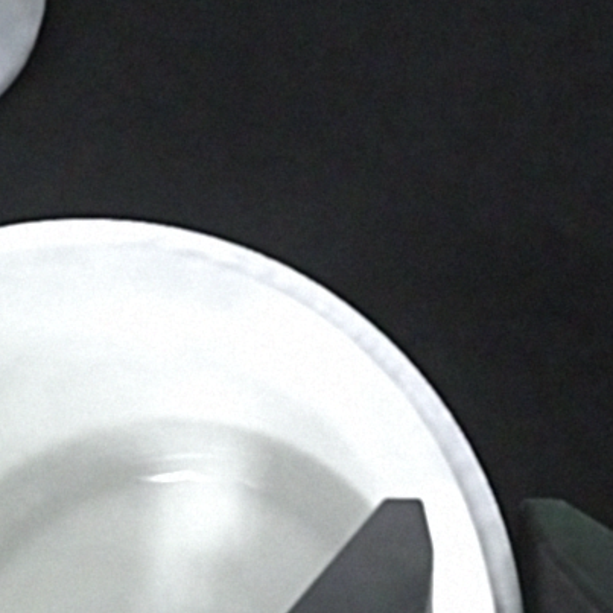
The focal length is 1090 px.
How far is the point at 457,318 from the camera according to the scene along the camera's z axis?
274 mm

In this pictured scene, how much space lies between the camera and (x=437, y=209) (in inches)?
11.27

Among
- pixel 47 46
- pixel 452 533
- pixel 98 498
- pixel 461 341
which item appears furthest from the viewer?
pixel 47 46

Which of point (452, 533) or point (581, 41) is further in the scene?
point (581, 41)

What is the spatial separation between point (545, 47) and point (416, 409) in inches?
9.09

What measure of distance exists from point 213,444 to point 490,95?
16.0cm

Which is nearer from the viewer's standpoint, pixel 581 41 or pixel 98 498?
pixel 98 498

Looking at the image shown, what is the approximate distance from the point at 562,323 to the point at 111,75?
139 millimetres

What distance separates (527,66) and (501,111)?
18 millimetres

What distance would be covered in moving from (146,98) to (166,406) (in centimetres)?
14.7

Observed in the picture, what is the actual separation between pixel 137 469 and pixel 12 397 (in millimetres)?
37

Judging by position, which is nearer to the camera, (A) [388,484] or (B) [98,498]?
(A) [388,484]

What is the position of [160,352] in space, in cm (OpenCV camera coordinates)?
(-2.0, 0.6, 14.7)

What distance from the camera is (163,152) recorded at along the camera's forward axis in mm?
290

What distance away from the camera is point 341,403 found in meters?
0.136

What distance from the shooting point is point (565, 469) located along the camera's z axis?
0.851 ft

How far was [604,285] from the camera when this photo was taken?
27.9 centimetres

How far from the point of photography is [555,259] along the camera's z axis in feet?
0.925

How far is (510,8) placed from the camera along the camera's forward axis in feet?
1.031

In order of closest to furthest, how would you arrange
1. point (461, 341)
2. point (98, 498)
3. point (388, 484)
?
point (388, 484) < point (98, 498) < point (461, 341)

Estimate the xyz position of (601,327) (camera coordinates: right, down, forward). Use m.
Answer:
(0.075, 0.005, 0.275)

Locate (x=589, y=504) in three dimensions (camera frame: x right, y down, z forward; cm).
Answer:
(6.7, 4.7, 25.6)

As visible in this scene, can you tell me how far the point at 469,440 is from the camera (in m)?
0.261
